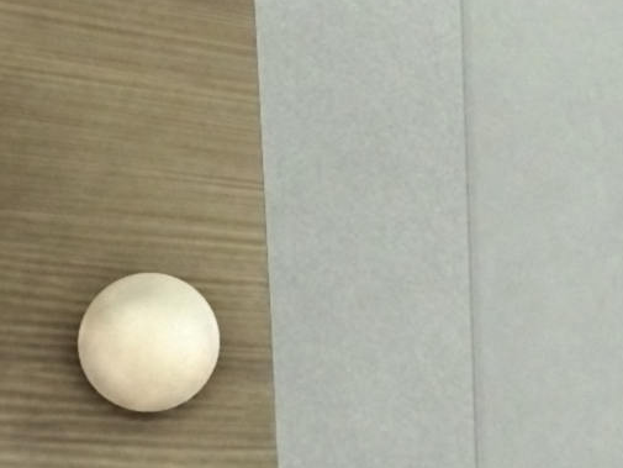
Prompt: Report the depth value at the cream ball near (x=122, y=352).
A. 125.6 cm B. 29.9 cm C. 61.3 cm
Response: B

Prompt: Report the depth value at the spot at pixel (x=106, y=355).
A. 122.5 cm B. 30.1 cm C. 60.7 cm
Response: B

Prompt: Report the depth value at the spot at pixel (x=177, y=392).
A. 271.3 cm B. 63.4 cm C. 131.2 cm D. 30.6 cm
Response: D

